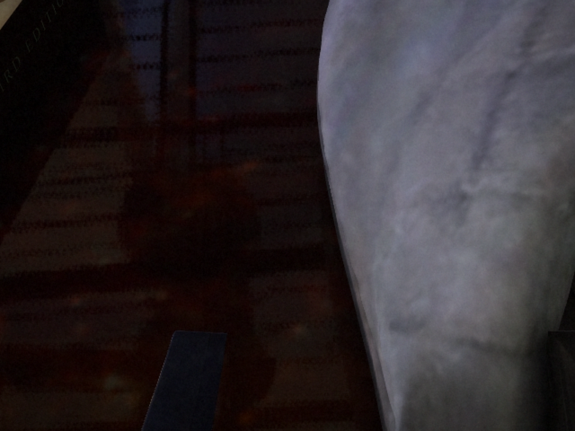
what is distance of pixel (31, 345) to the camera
16.2 cm.

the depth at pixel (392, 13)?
15.0 cm.

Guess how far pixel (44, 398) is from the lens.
15.4 cm.

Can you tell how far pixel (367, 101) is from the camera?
14.2 cm.

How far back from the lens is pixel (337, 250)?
17.5 cm.

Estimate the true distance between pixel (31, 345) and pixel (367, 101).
9.0 cm.

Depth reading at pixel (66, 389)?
15.5 cm.

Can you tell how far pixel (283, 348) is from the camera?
15.9 cm.

